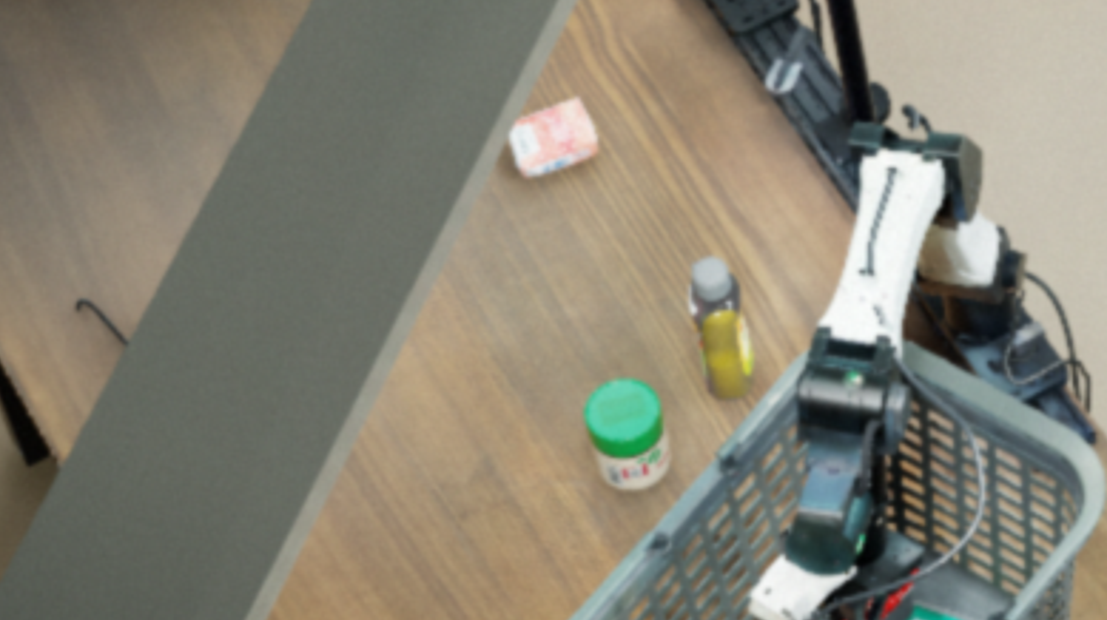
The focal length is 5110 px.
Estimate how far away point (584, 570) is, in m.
4.473
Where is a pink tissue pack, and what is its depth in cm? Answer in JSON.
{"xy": [564, 140], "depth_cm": 471.8}
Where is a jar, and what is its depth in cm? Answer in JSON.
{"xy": [624, 479], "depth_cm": 449.4}
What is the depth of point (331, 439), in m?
2.219
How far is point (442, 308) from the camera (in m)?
4.661
